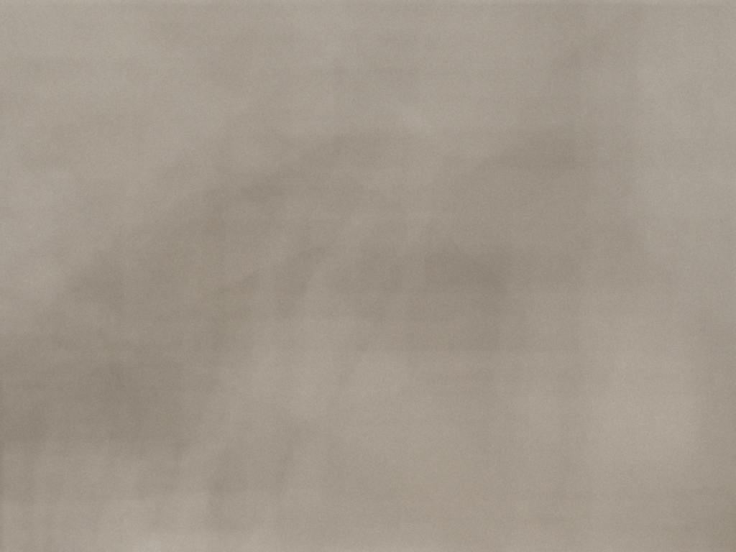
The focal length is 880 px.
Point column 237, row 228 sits 7.8 centimeters from the camera.
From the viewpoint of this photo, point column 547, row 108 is 7.7 centimeters away.
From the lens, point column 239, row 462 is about 8.0 centimeters away.
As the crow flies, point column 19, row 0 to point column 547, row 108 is 4.6 centimeters.
